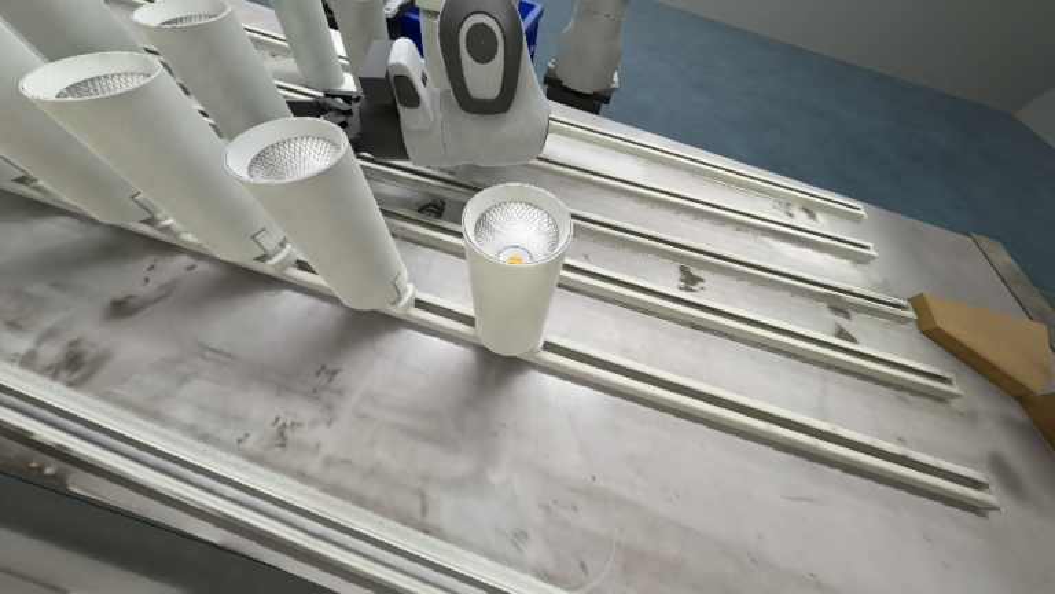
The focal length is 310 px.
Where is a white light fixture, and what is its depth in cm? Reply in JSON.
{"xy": [116, 128], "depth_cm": 21.7}
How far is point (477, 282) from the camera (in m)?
0.227
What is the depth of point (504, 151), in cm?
38.6
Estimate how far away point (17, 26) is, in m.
0.284
